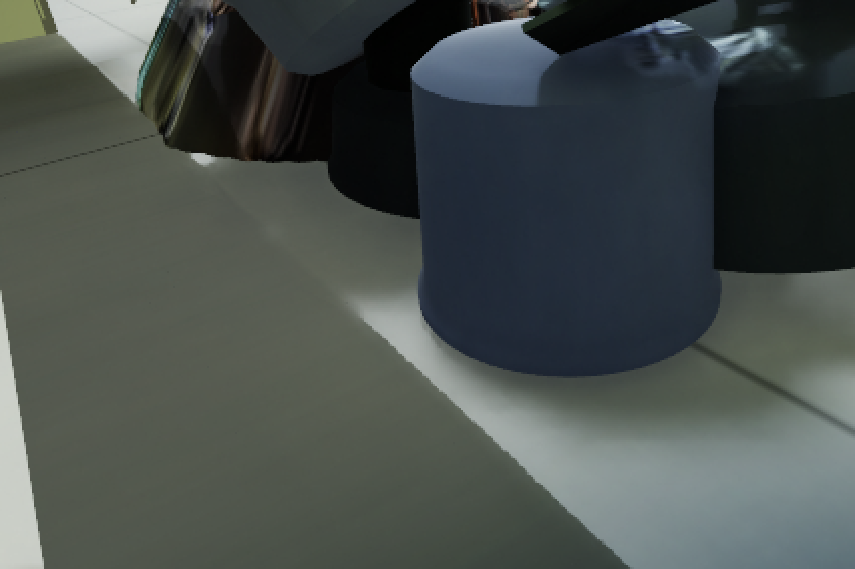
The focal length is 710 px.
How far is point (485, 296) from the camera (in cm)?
19.4
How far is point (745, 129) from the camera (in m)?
0.18
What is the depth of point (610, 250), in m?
0.18
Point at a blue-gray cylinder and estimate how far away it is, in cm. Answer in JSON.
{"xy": [602, 145], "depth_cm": 16.7}
